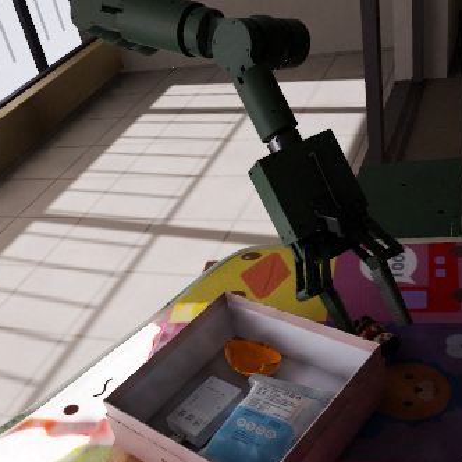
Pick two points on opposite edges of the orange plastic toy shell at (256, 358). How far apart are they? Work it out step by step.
True size ≈ 6.2 cm
Edges: (225, 356), (280, 360)
Apparent size = √((280 - 225)² + (360 - 356)²) = 55 px
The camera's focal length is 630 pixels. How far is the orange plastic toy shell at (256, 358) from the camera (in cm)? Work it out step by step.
Distance from the camera = focal length × true size / apparent size = 630 × 6.2 / 55 = 71.0 cm
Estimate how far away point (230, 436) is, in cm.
58.1
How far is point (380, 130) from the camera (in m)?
1.729
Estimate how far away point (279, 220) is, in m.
0.674
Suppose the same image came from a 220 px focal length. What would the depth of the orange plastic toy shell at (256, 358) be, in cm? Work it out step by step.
Distance from the camera = focal length × true size / apparent size = 220 × 6.2 / 55 = 24.8 cm
